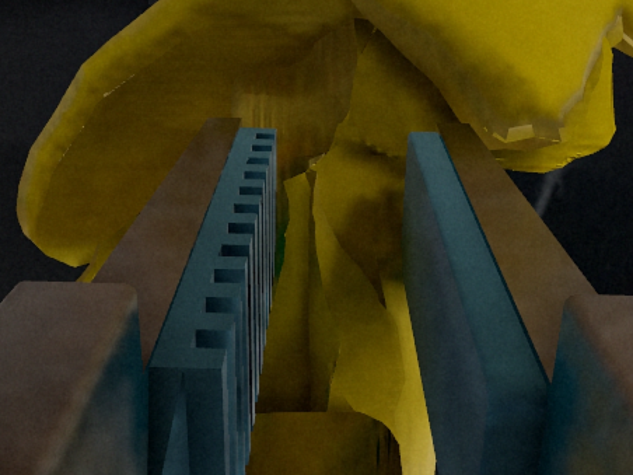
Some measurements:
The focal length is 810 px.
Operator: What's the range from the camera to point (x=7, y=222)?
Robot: About 39.2 cm.
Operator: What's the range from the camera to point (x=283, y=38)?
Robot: About 10.1 cm.
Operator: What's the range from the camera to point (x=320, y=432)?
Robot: About 7.1 cm.
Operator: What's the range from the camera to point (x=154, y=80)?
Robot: About 11.0 cm.
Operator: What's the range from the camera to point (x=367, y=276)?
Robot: About 8.7 cm.
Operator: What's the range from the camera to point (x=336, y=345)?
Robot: About 7.6 cm.
